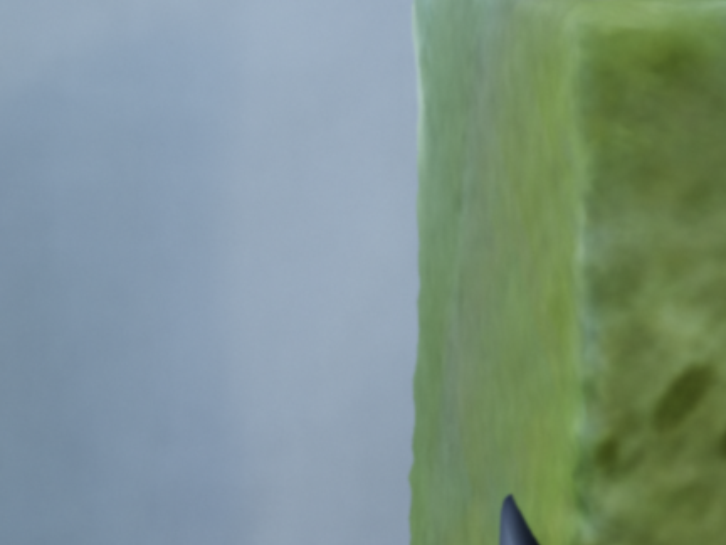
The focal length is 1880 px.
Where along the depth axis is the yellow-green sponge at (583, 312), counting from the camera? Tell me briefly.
Maybe 138 mm.
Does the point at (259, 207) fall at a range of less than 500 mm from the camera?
yes
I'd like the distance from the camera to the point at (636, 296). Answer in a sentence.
The point at (636, 296) sits about 137 mm away.
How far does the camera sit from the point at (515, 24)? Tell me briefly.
Maybe 156 mm.
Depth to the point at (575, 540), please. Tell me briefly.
Roughly 143 mm from the viewpoint.
